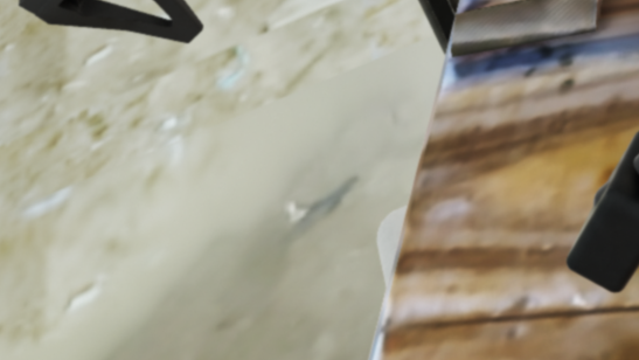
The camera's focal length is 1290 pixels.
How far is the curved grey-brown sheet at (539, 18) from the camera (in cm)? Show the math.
True size ≈ 8.9 cm
Endpoints: (452, 35), (601, 7)
Size in the image = √((601 − 452)² + (35 − 7)²) = 152 px
Distance = focal length × true size / size in the image = 1290 × 8.9 / 152 = 75.5 cm
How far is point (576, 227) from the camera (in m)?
0.644
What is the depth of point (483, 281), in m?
0.647
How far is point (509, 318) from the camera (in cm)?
62.5
